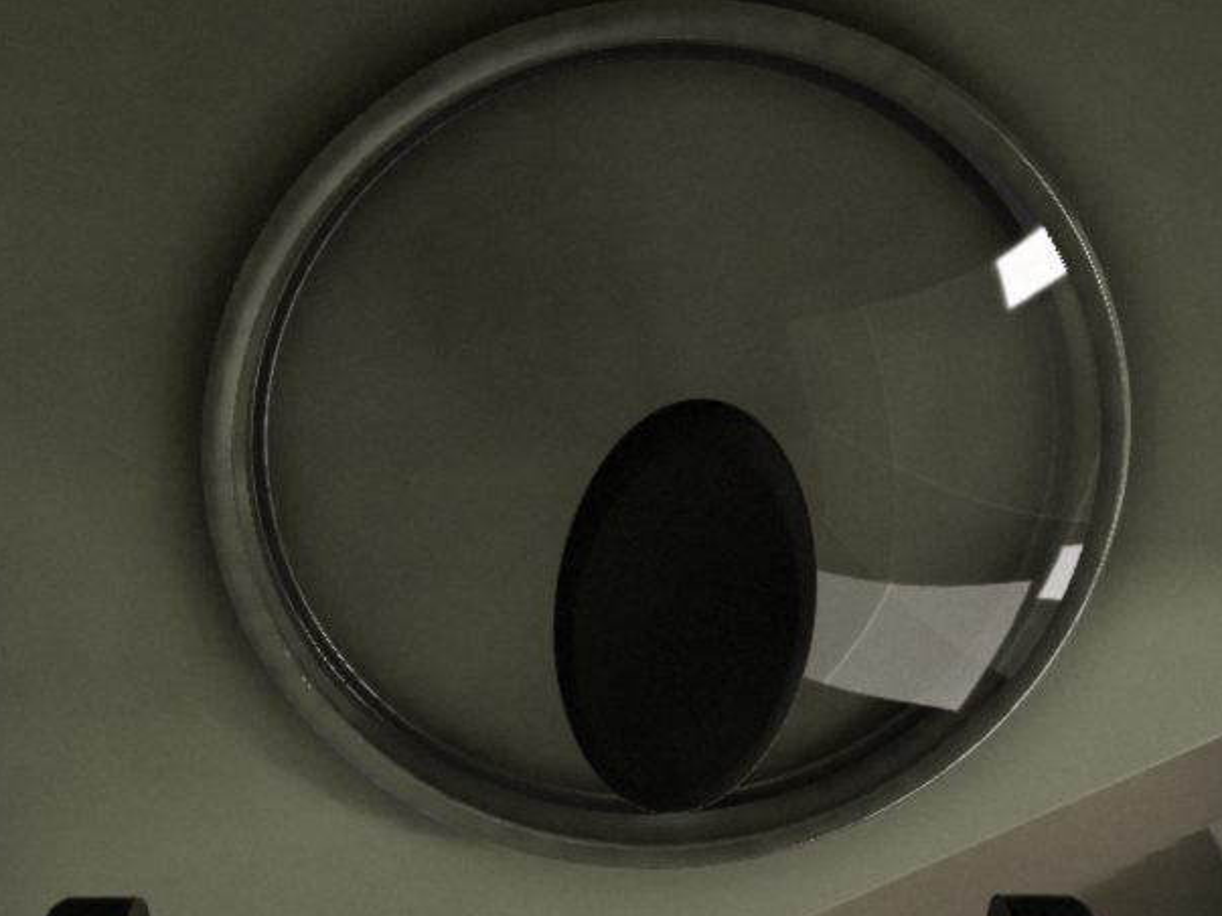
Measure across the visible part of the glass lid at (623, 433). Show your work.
Physical span ~ 14.8 cm
Endpoints: (202, 433), (1130, 433)
Span in pixels = 1130 - 202 = 928 px
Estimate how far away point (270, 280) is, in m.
0.22
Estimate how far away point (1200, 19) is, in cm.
21.5
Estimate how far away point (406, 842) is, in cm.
27.3
